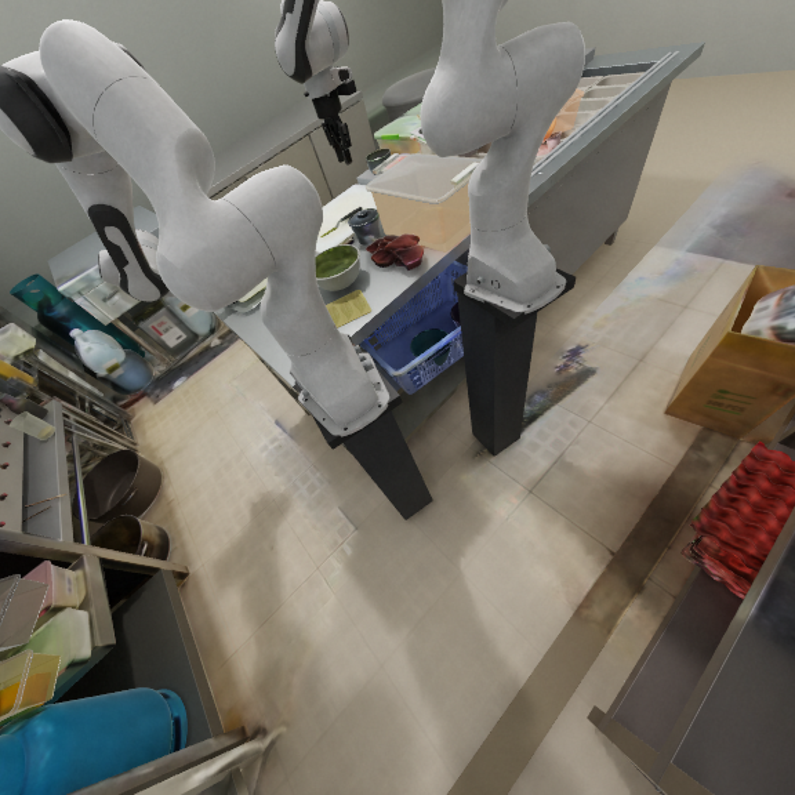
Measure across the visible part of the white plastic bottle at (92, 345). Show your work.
Real span ≈ 38.7 cm
Endpoints: (75, 328), (115, 368)
Span in pixels = √((115 − 75)² + (368 − 328)²) = 57 px
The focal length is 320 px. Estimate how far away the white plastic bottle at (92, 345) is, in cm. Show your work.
Depth = focal length × real span / span in pixels = 320 × 38.7 / 57 = 217.3 cm
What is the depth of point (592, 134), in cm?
106.0
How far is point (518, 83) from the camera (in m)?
0.463
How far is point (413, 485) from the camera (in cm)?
112.9
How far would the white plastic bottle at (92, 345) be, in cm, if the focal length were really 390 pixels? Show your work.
Depth = focal length × real span / span in pixels = 390 × 38.7 / 57 = 264.8 cm
